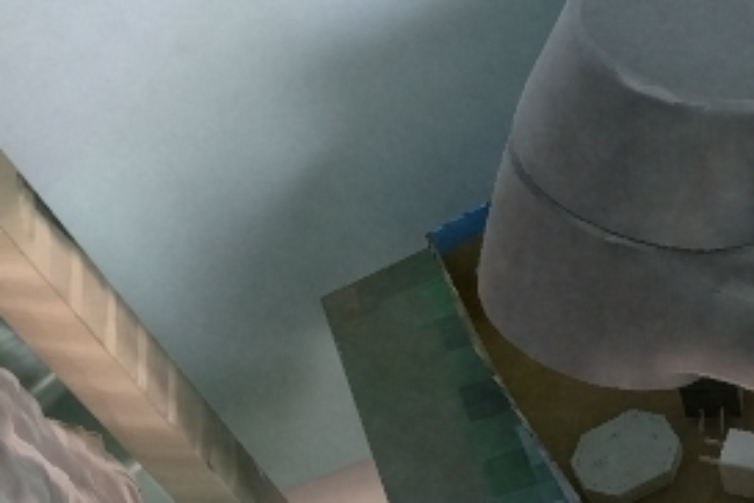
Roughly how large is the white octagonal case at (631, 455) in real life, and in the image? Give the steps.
Physical span ~ 7.0 cm
Opposite edges: (579, 483), (673, 433)
Apparent span = sqrt((673 - 579)**2 + (483 - 433)**2) = 106 px
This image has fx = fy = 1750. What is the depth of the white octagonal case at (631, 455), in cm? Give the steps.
Distance = focal length * physical span / apparent span = 1750 * 7.0 / 106 = 115.6 cm
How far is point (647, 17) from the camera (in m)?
0.520
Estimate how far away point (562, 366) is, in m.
0.558
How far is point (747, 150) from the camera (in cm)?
50.0
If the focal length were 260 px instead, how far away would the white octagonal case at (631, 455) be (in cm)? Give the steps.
Distance = focal length * physical span / apparent span = 260 * 7.0 / 106 = 17.2 cm
